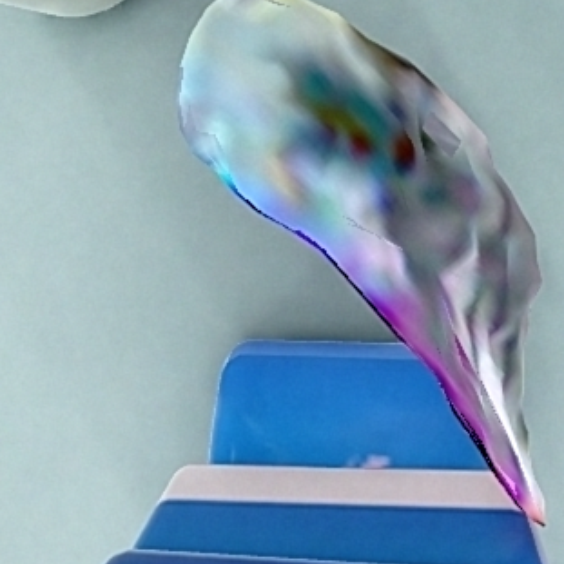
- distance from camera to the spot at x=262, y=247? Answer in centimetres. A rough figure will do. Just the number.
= 26
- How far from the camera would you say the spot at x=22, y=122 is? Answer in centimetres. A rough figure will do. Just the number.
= 26
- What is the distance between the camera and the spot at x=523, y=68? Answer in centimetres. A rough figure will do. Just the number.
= 23
